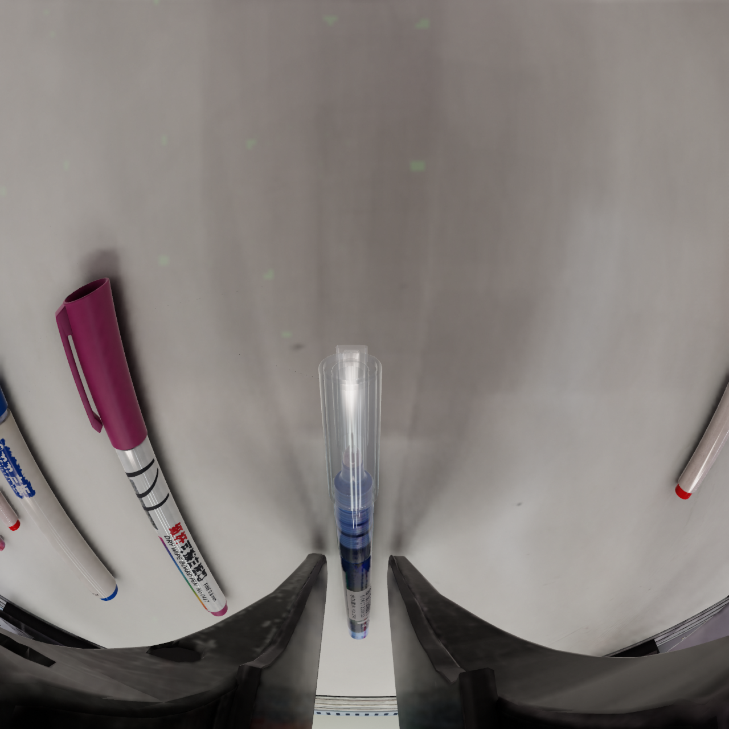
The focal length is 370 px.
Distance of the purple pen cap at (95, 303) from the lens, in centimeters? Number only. 6
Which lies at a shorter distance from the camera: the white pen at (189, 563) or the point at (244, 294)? point at (244, 294)
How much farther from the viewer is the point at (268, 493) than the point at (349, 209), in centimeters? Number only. 4
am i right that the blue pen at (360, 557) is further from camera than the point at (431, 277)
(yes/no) Yes
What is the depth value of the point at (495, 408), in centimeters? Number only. 9
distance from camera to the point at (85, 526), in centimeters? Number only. 12
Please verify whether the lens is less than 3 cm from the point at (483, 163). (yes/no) No
